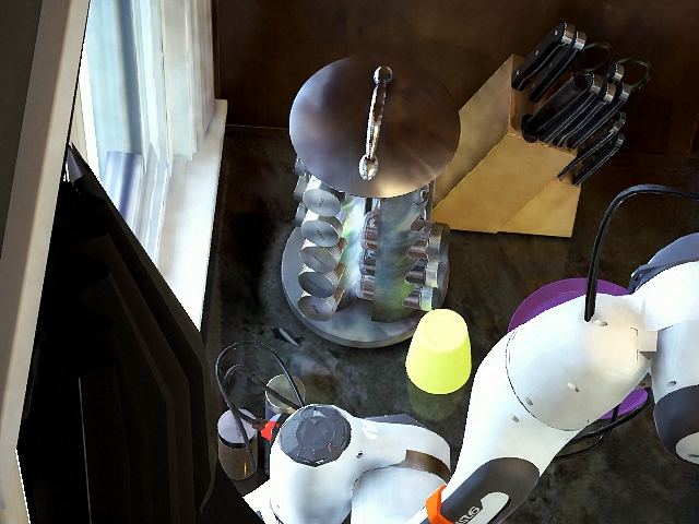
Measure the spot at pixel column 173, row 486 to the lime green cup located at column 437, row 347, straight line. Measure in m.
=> roughly 0.91 m
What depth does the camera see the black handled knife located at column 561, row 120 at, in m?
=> roughly 2.78 m
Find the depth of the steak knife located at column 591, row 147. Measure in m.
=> roughly 2.82 m
